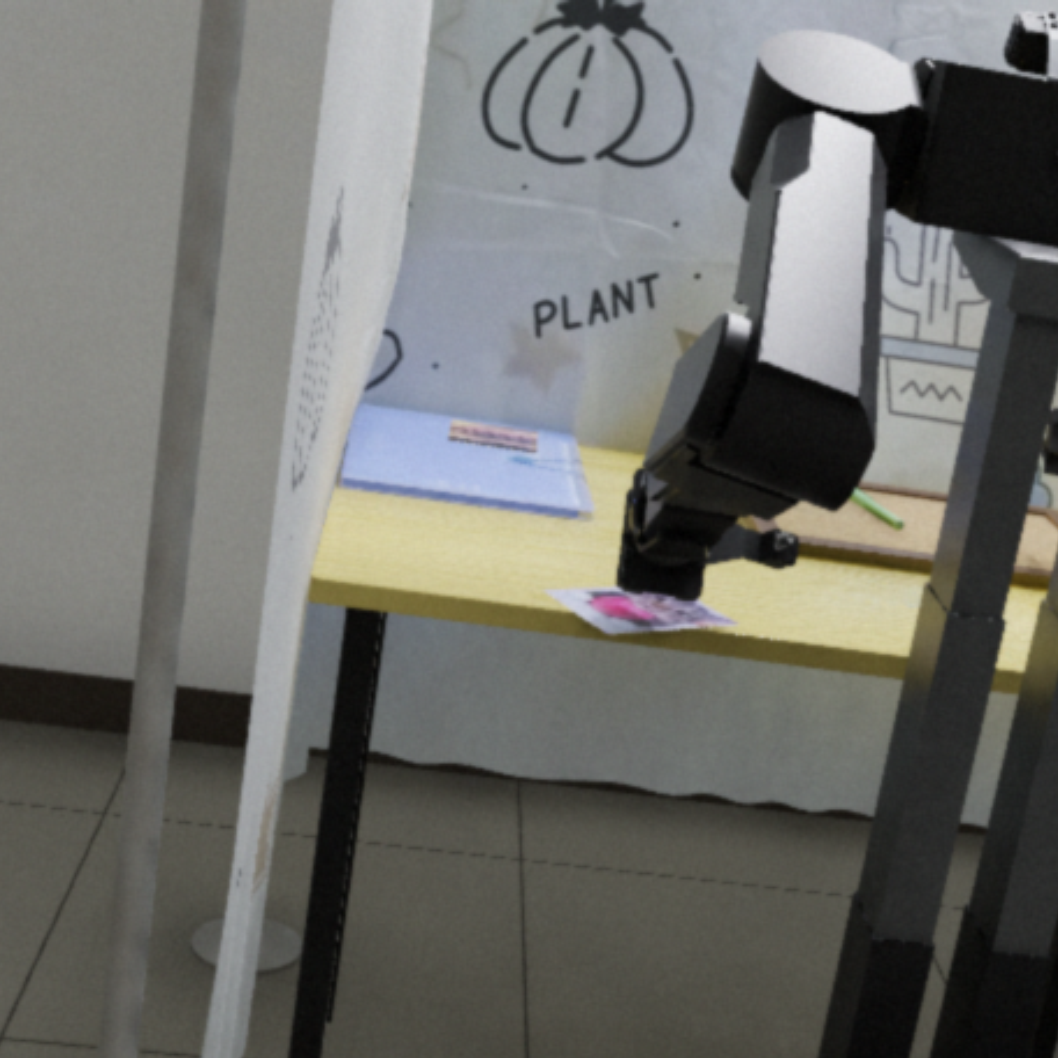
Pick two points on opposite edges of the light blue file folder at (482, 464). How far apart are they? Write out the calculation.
Actual span ~ 24.8 cm
Edges: (348, 445), (586, 479)
Span in pixels = sqrt((586 - 348)**2 + (479 - 445)**2) = 240 px
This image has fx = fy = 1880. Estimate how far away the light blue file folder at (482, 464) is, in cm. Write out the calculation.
Distance = focal length * actual span / span in pixels = 1880 * 24.8 / 240 = 194.3 cm
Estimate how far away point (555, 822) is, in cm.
293.7
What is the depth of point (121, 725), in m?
2.958
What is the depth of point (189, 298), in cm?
104.4
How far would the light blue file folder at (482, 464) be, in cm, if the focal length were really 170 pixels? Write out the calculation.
Distance = focal length * actual span / span in pixels = 170 * 24.8 / 240 = 17.6 cm
